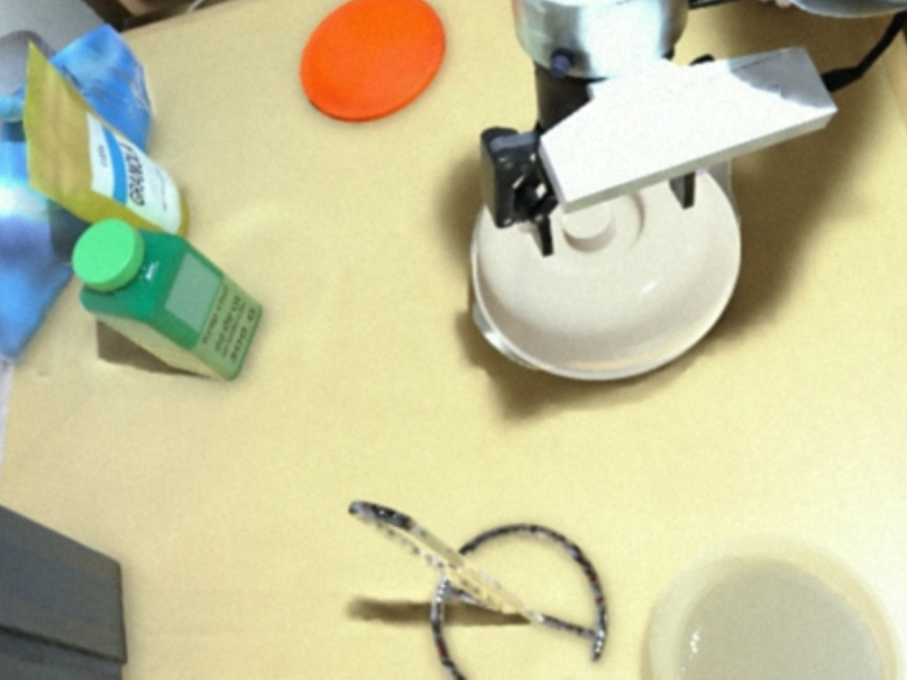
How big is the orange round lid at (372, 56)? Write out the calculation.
True size ~ 15.6 cm
Edges: (319, 110), (426, 3)
Size in pixels = sqrt((426 - 319)**2 + (110 - 3)**2) = 151 px
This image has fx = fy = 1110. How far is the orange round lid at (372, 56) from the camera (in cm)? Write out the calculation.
Depth = focal length * true size / size in pixels = 1110 * 15.6 / 151 = 114.7 cm
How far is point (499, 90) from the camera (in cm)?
107.5
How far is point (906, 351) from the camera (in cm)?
83.3
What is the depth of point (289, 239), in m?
1.079
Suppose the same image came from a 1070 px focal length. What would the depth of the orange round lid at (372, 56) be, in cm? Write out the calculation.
Depth = focal length * true size / size in pixels = 1070 * 15.6 / 151 = 110.5 cm
